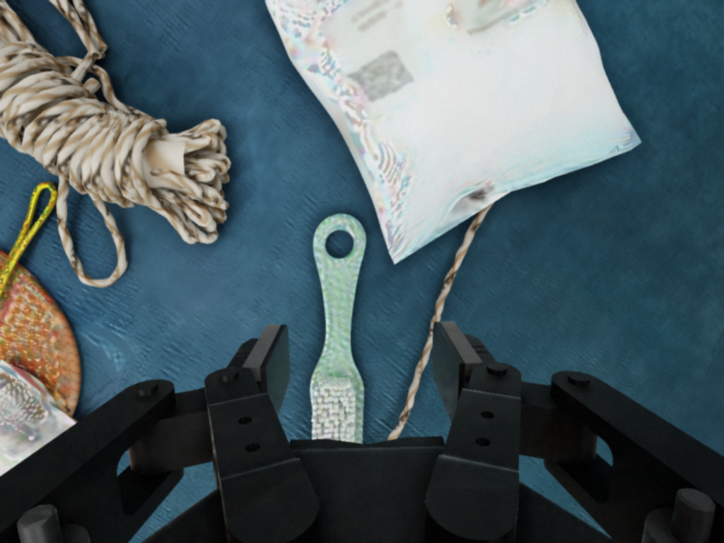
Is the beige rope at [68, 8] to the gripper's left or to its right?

Hmm, left.

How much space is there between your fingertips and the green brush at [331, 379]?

Estimated at 11.1 centimetres.

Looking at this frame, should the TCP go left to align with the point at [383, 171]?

nope

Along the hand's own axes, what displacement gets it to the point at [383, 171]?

In the gripper's frame, the offset from the fingertips to the point at [383, 171] is 1.2 centimetres to the right, 6.2 centimetres up and 6.7 centimetres forward.

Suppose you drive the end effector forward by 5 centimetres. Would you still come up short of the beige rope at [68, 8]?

yep

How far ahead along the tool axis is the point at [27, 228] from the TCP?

Estimated 9.6 centimetres.

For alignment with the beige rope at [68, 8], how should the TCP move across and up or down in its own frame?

You'd move 13.9 centimetres to the left and 13.8 centimetres up.

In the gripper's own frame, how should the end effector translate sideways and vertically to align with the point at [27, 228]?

In the gripper's frame, pointing the fingers straight at the point at [27, 228] calls for a shift of 17.9 centimetres to the left and 3.1 centimetres up.

